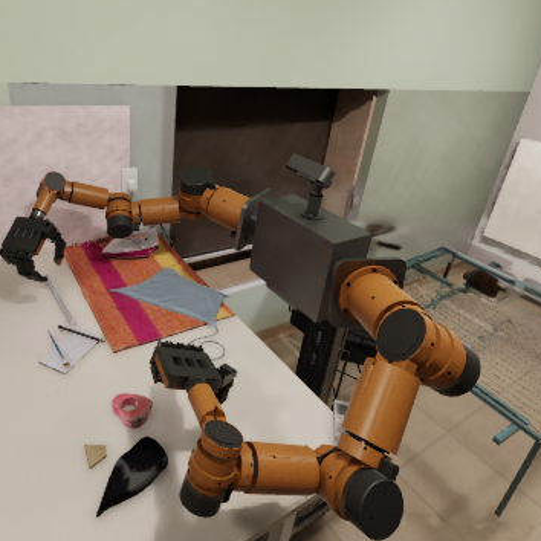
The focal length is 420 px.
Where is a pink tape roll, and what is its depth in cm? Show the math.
Pixel: (127, 417)
Opposite edges: (111, 405), (149, 415)
Size in the image = sqrt((149 - 111)^2 + (415 - 405)^2) = 39 px
Real size: about 10.2 cm
Depth = focal length * real size / size in the image = 420 * 10.2 / 39 = 109.8 cm
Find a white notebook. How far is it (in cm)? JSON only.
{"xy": [72, 355], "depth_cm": 125.8}
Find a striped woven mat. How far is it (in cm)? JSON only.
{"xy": [112, 318], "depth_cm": 142.7}
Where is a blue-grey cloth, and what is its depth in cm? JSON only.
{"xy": [188, 301], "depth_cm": 155.4}
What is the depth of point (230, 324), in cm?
147.2
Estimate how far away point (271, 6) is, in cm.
190.6
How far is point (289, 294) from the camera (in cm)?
131.2
